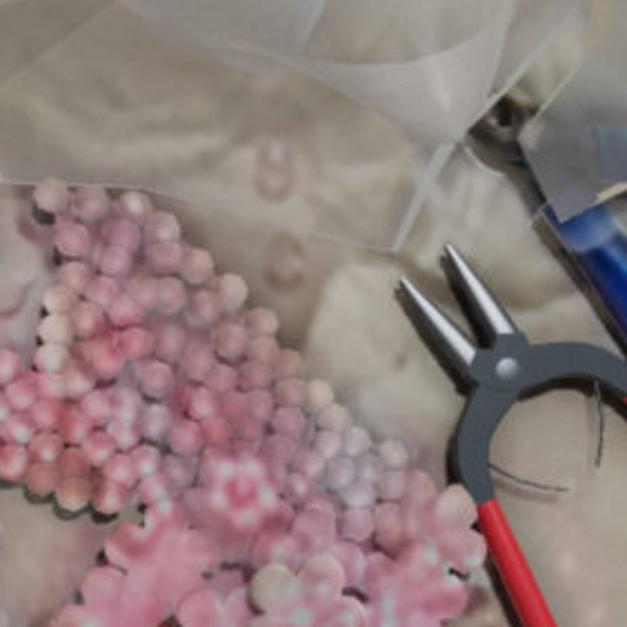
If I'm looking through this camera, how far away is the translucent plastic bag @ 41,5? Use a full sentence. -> The distance between the lens and the translucent plastic bag @ 41,5 is 37.5 cm.
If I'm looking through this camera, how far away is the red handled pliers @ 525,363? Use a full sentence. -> The distance between the lens and the red handled pliers @ 525,363 is 40.3 cm.
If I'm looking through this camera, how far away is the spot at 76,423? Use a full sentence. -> The distance between the lens and the spot at 76,423 is 38.4 cm.
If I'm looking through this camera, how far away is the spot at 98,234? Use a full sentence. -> The distance between the lens and the spot at 98,234 is 39.8 cm.
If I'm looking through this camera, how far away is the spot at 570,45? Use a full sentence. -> The distance between the lens and the spot at 570,45 is 42.5 cm.
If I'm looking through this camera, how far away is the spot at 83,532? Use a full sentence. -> The distance between the lens and the spot at 83,532 is 39.0 cm.
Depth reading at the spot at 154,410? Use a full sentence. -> The camera depth at the spot at 154,410 is 38.5 cm.
